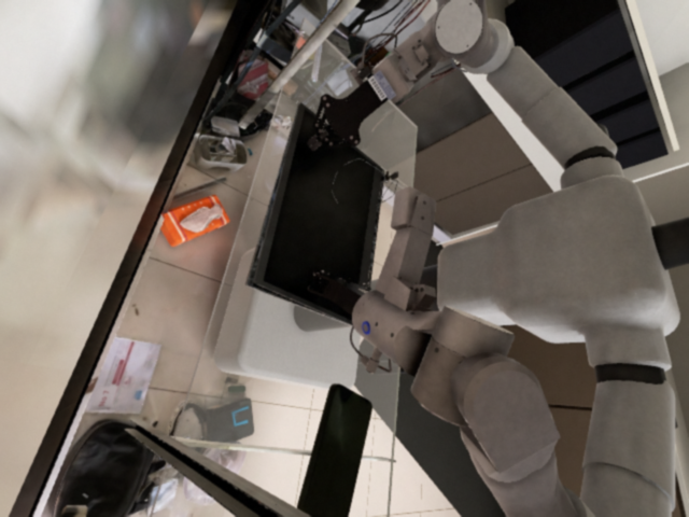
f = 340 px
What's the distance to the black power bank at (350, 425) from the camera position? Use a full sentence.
The black power bank at (350, 425) lies at roughly 18.8 inches from the camera.

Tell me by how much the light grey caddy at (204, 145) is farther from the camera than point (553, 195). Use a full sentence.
Subtracting the depth of point (553, 195) from that of the light grey caddy at (204, 145) gives 28.5 inches.

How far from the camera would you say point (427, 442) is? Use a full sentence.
The distance between the lens and point (427, 442) is 75.2 inches.

